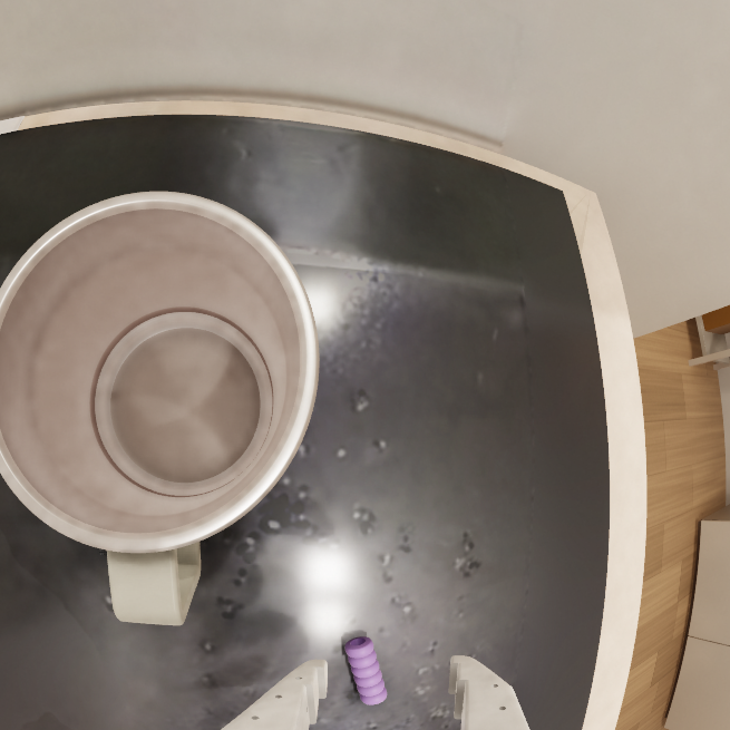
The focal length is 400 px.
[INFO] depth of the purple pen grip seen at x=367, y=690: 148 millimetres
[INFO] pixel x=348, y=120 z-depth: 236 millimetres
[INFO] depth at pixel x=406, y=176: 236 millimetres
